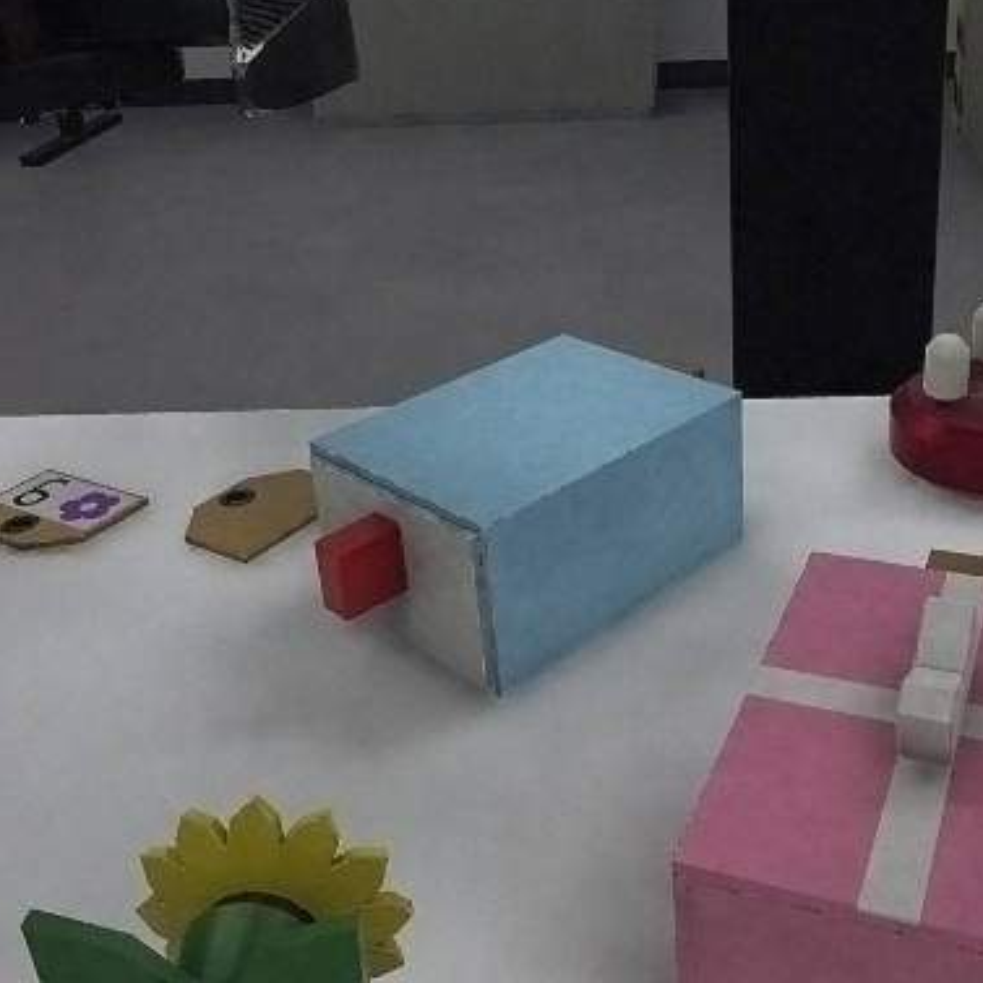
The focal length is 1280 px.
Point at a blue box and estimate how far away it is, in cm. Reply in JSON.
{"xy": [538, 441], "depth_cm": 36.7}
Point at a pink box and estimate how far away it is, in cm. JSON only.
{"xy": [916, 820], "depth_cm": 22.5}
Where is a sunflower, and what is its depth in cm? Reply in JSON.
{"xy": [293, 900], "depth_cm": 17.0}
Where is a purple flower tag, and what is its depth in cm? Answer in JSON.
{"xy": [45, 512], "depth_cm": 44.9}
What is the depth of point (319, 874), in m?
0.170
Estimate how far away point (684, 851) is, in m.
0.220
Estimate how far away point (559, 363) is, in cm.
41.9
